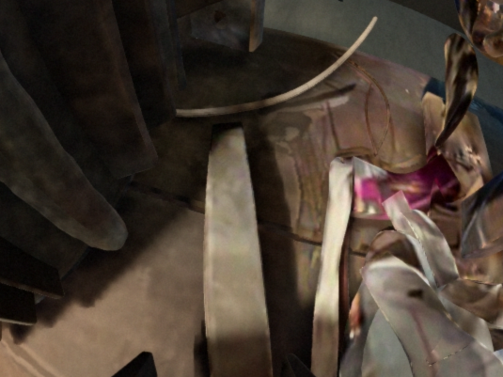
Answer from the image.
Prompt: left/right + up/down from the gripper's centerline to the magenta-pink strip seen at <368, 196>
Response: 2.6 in to the right / 1.6 in up

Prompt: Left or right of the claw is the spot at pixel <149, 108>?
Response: left

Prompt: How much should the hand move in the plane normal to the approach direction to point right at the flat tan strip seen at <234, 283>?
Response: 0.2 in to the right / 1.0 in up

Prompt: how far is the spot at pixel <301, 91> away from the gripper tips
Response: about 5.8 in

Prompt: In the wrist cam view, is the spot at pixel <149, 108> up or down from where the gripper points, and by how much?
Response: 3.1 in up

